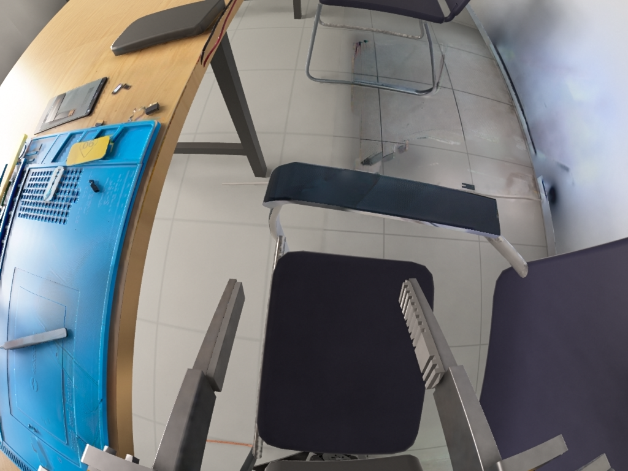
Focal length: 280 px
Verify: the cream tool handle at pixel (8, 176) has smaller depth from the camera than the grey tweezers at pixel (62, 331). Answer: no
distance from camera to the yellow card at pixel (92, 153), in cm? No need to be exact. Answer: 23 centimetres
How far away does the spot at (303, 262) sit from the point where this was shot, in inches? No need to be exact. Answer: 19 inches
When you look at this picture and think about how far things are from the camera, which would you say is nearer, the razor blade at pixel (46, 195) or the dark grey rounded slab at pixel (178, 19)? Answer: the razor blade
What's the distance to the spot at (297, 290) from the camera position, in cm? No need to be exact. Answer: 48 centimetres
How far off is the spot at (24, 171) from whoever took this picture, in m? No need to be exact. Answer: 0.23 metres
